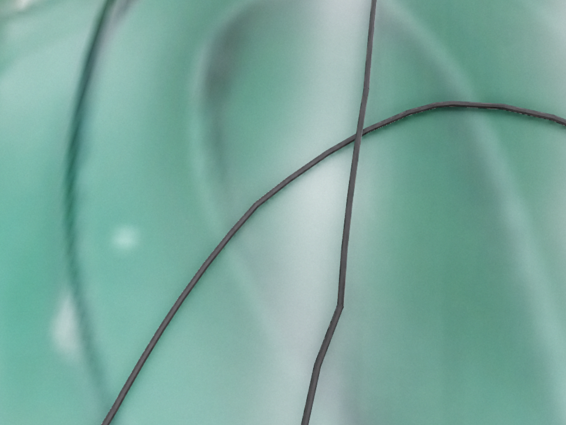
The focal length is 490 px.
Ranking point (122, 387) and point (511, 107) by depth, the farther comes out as point (511, 107).
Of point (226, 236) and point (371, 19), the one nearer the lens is point (226, 236).
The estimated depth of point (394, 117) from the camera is 11.5 inches.
